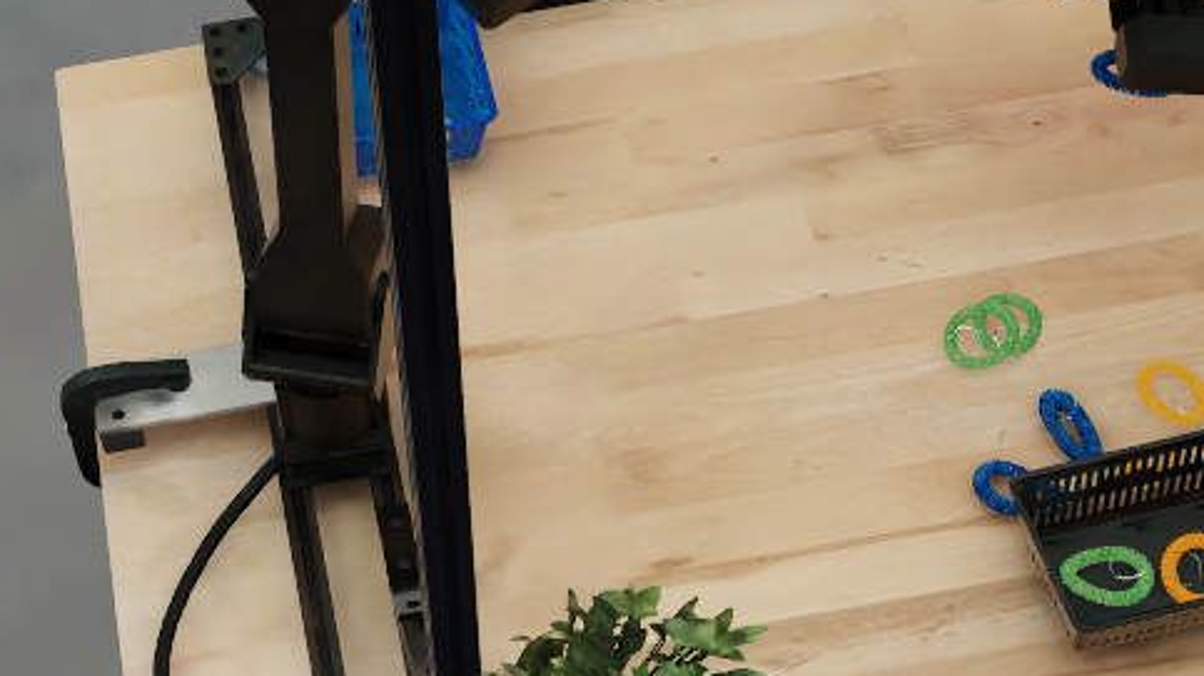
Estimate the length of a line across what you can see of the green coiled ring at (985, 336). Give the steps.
Actual size ≈ 4.7 cm
Opposite edges: (945, 336), (1019, 336)
Size in the image = 1019 - 945 = 74 px
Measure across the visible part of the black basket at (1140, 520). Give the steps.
Actual size ≈ 11.3 cm
Opposite edges: (1147, 441), (1192, 623)
Size in the image = √((1192 - 1147)² + (623 - 441)²) = 187 px
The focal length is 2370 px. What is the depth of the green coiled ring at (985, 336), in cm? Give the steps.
Distance from the camera = focal length · actual size / size in the image = 2370 · 4.7 / 74 = 150.5 cm
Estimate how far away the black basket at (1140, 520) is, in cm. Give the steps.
Distance from the camera = focal length · actual size / size in the image = 2370 · 11.3 / 187 = 143.2 cm
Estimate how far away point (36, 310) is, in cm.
269.3
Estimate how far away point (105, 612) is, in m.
2.468
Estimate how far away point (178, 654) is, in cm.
146.0
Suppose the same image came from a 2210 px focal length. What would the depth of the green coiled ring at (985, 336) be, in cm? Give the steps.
Distance from the camera = focal length · actual size / size in the image = 2210 · 4.7 / 74 = 140.4 cm
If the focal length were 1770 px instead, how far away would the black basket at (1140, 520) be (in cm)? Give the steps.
Distance from the camera = focal length · actual size / size in the image = 1770 · 11.3 / 187 = 107.0 cm
